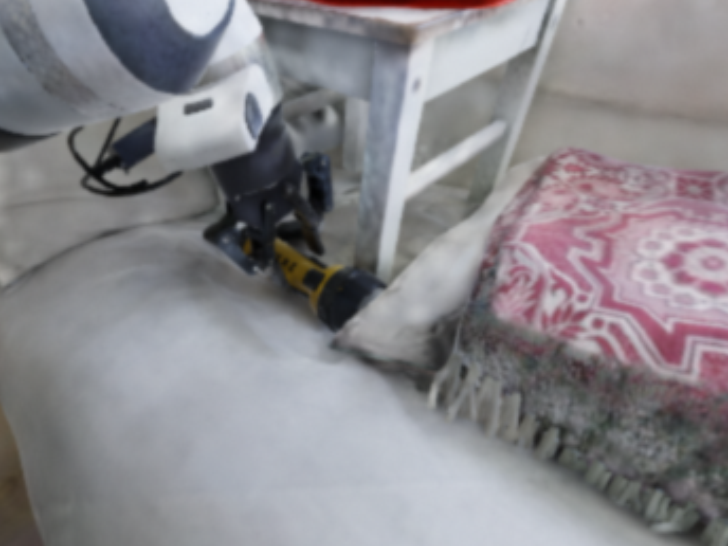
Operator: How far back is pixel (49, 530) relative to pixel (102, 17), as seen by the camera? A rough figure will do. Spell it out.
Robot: Nine centimetres.
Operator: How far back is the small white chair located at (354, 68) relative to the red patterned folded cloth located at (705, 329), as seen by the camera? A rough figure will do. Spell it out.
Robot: Seven centimetres.
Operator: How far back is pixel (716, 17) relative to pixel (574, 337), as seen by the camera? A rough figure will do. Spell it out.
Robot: Twenty-one centimetres.
